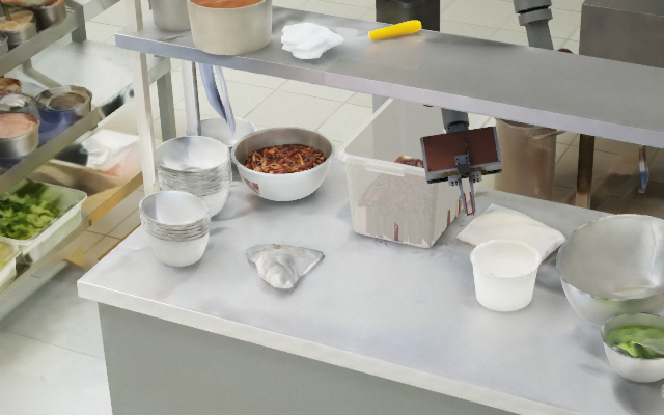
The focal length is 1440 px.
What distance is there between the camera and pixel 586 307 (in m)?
2.737

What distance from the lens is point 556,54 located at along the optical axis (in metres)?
2.772

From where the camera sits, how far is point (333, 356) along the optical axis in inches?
109.05

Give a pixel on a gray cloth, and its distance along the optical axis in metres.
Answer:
(281, 259), 2.983 metres

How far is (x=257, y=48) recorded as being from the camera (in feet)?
9.273

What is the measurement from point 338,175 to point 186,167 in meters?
0.365

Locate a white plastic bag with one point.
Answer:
[321,39]

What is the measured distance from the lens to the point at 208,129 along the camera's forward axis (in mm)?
3471

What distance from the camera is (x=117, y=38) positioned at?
2925mm

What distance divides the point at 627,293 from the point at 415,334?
0.450 metres

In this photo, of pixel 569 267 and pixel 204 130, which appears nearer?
pixel 569 267

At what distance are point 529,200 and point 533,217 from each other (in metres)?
0.073

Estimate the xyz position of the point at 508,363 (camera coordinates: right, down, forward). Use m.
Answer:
(0.333, 0.294, 2.703)

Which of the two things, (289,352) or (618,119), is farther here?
(289,352)

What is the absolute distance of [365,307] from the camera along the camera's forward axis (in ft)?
9.442

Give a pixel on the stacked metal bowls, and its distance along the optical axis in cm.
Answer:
(155,206), 305.9 cm

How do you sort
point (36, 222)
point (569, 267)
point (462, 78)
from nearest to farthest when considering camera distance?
point (462, 78) → point (569, 267) → point (36, 222)

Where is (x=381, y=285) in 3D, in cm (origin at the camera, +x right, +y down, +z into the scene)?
(10.1, 16.1, 294.5)

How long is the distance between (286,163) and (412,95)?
0.677 metres

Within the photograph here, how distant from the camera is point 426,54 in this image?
9.149 ft

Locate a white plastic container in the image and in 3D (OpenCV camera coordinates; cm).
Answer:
(521, 260), at (38.4, 10.8, 291.5)
